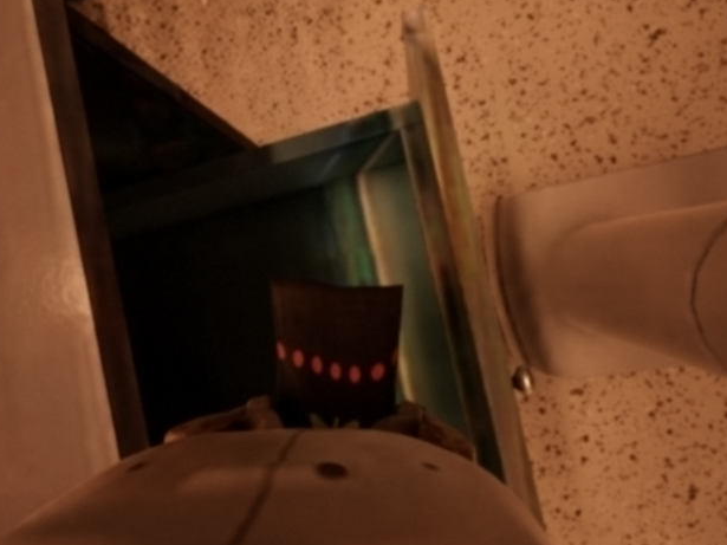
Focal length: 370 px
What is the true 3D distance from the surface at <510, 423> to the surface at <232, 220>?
Roughly 13.2in.
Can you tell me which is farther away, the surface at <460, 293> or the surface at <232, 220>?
The surface at <232, 220> is further.
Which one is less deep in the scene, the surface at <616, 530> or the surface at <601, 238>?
The surface at <601, 238> is nearer.
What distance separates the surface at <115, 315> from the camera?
About 6.5in from the camera.
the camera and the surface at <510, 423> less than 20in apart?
Yes.
